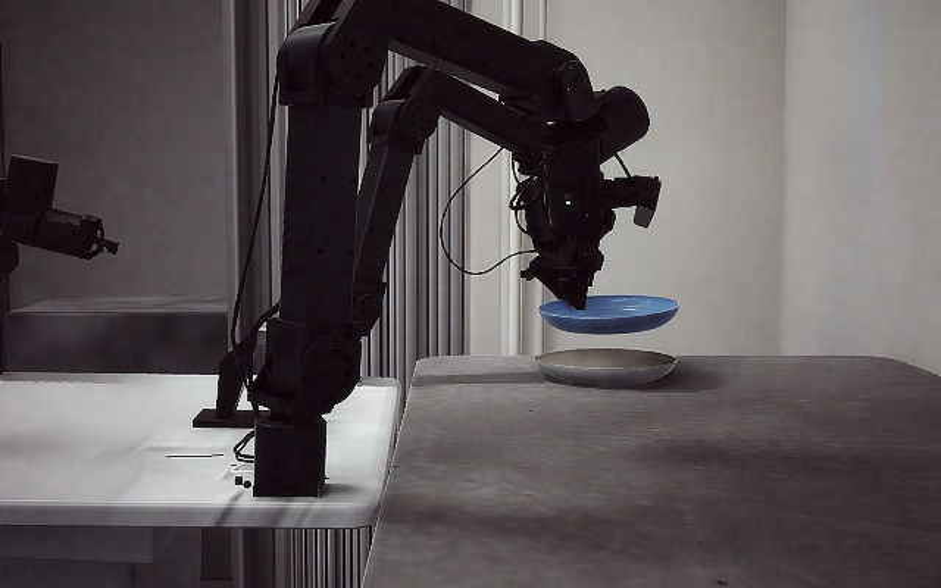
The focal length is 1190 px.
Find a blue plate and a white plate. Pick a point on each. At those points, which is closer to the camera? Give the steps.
Blue plate: pixel (585, 321), depth ≈ 158.2 cm
White plate: pixel (625, 360), depth ≈ 176.3 cm
Depths: 158.2 < 176.3
Closer to the camera: blue plate
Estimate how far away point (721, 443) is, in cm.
125.9
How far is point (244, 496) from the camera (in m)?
1.011
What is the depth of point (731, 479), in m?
1.101
